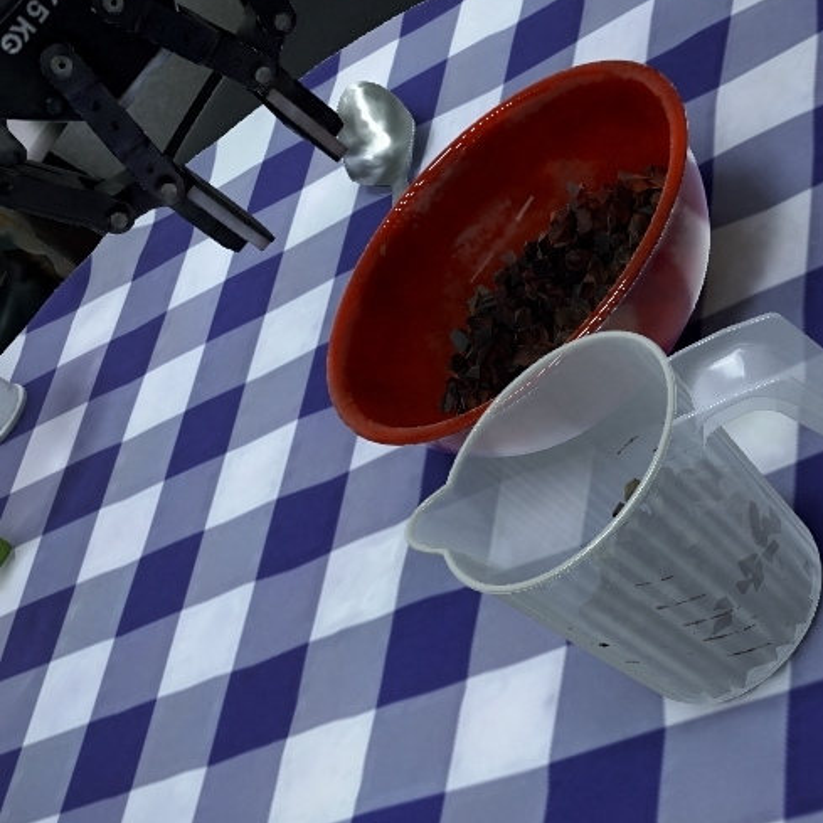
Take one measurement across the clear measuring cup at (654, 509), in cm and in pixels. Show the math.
Real span ≈ 10.5 cm
Endpoints: (564, 637), (787, 321)
Span in pixels = √((787 − 564)² + (637 − 321)²) = 387 px
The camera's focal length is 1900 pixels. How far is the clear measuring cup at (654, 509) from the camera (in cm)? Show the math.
Depth = focal length × real span / span in pixels = 1900 × 10.5 / 387 = 51.6 cm
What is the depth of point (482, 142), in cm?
72.3
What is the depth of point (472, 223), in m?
0.73
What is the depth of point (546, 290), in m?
0.68
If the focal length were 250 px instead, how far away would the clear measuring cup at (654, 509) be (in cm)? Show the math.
Depth = focal length × real span / span in pixels = 250 × 10.5 / 387 = 6.8 cm
